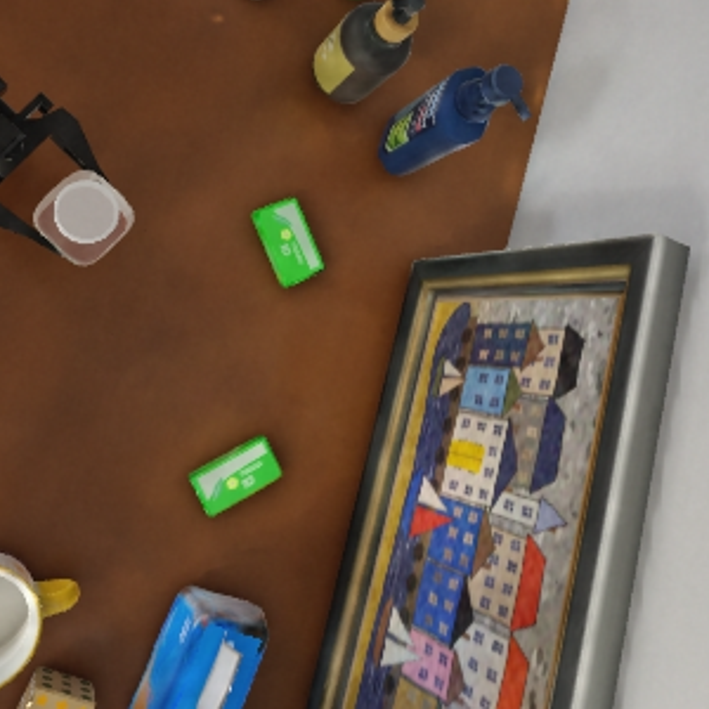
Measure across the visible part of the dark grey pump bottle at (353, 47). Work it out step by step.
Physical size ≈ 7.3 cm
Endpoints: (334, 28), (386, 80)
Size in pixels = sqrt((386 - 334)^2 + (80 - 28)^2) = 74 px
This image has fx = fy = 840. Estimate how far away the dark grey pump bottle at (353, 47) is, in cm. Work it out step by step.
Depth = focal length * physical size / size in pixels = 840 * 7.3 / 74 = 82.9 cm
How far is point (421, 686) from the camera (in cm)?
72.7
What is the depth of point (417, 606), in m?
0.767
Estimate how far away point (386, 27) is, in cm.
77.4
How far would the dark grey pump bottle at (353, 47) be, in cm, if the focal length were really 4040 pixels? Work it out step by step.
Depth = focal length * physical size / size in pixels = 4040 * 7.3 / 74 = 398.5 cm
